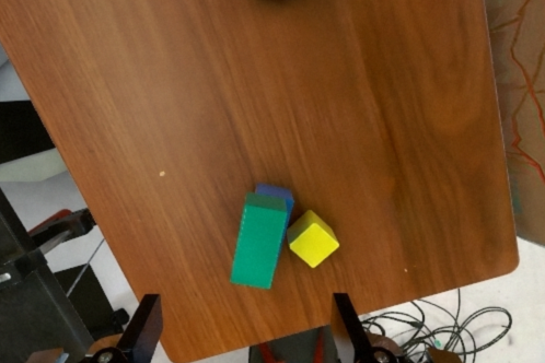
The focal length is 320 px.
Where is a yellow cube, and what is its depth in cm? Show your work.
Location: (301, 237)
Opposite edges: (294, 222), (327, 255)
Size in the image = √((327 - 294)² + (255 - 222)²) = 47 px
Real size ≈ 3.9 cm
Depth = focal length · real size / size in the image = 320 · 3.9 / 47 = 26.6 cm
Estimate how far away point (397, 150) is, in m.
0.257
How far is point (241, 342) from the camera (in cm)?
31.4
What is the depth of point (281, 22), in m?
0.232
